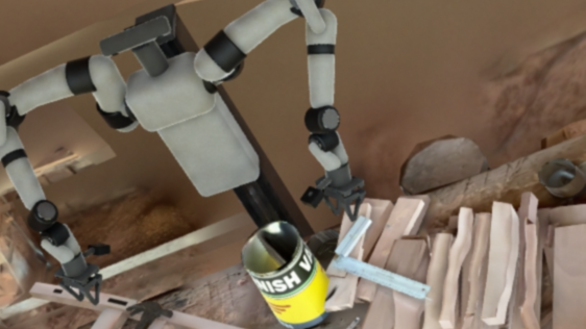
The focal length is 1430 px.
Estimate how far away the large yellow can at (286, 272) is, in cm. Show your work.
Real size: about 26.6 cm
Endpoints: (258, 228), (318, 322)
Size in the image = sqrt((318 - 258)^2 + (322 - 228)^2) = 112 px
Depth = focal length * real size / size in the image = 1430 * 26.6 / 112 = 339.6 cm
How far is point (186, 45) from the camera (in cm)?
356.2
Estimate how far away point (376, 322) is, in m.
3.269
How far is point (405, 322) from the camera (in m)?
3.208
